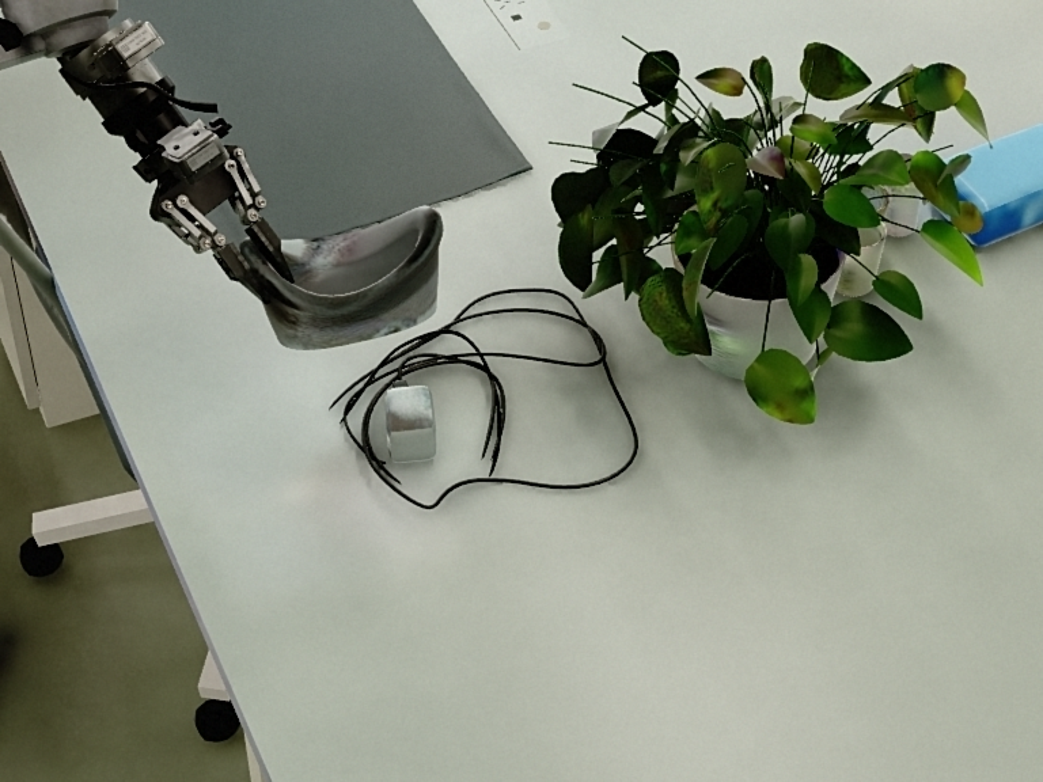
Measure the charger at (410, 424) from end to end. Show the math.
Real size ≈ 6.9 cm
Edge pixels: (407, 387), (413, 461)
Size in the image = sqrt((413 - 407)^2 + (461 - 387)^2) = 74 px
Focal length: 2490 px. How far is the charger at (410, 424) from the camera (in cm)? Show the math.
Depth = focal length * real size / size in the image = 2490 * 6.9 / 74 = 232.2 cm
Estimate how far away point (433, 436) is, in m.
2.270
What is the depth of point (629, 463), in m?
2.278
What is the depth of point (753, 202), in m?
2.221
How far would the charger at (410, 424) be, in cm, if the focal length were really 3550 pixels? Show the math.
Depth = focal length * real size / size in the image = 3550 * 6.9 / 74 = 331.0 cm
